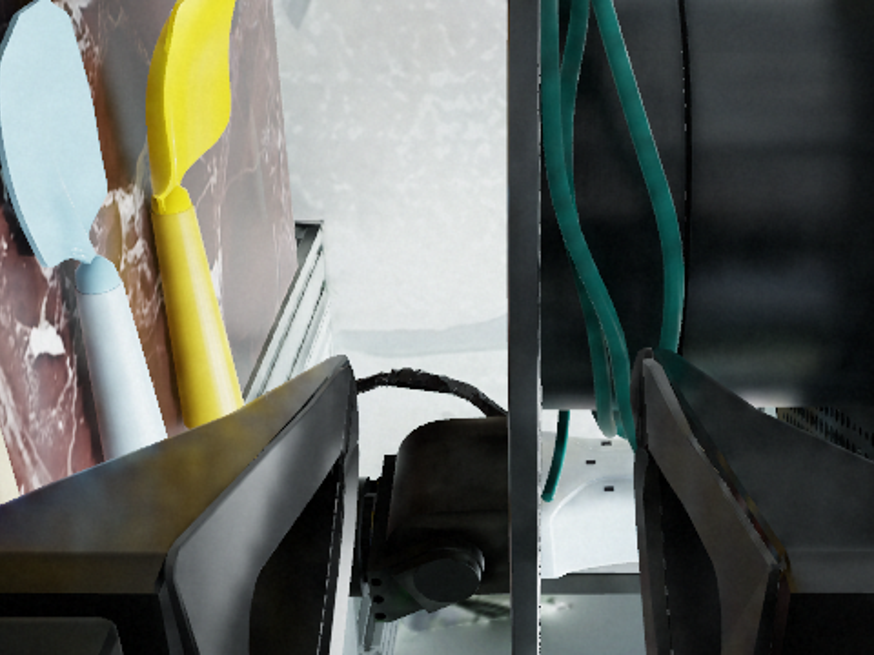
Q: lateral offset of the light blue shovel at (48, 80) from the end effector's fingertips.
153mm left

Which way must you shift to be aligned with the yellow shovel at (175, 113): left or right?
left

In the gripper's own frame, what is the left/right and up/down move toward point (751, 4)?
39mm right, 32mm up

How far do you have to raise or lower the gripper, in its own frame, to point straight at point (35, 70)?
38mm down

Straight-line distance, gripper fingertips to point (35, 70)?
287mm

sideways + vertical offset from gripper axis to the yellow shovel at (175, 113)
142mm left, 91mm down

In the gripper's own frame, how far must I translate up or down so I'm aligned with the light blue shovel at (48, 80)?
45mm down

